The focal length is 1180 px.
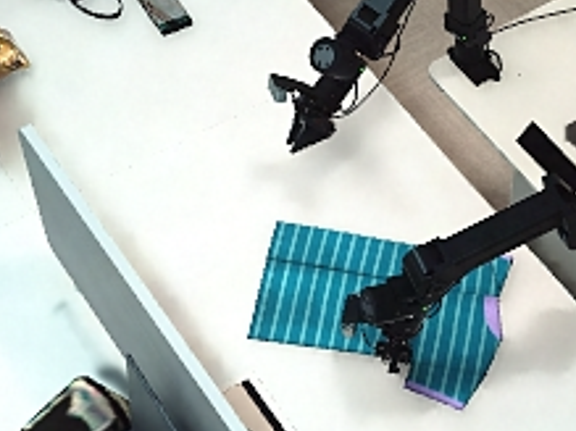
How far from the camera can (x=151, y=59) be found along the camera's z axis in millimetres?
2471

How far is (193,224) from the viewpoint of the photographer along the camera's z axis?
2.227 meters

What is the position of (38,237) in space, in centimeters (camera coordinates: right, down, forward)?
(-43.7, 4.3, 222.7)

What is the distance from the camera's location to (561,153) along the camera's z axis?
228.0 centimetres

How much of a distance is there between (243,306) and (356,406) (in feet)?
0.919

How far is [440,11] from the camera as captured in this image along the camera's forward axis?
3.569m

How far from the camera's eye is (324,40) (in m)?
2.031

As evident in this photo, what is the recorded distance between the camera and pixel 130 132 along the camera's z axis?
2.361m

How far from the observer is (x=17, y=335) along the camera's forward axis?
2110 millimetres

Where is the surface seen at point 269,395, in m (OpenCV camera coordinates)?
(-0.030, 0.302, 2.009)

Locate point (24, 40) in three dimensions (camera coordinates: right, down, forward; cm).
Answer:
(-51.0, -34.3, 251.3)

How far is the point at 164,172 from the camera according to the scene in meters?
2.301

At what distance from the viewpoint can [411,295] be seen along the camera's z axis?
1.831 meters
